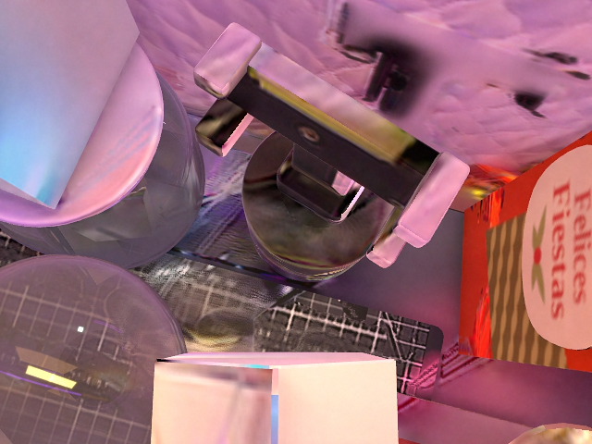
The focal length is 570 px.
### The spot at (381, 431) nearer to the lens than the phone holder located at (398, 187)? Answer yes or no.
Yes.

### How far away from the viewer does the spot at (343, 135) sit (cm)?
It's 16.7 cm away.

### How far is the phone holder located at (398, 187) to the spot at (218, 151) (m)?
I get 0.062 m.

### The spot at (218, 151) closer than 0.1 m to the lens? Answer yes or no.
No.

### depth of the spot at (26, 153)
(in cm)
Estimated at 18.4 cm.

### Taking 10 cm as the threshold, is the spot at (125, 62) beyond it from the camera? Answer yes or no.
Yes.

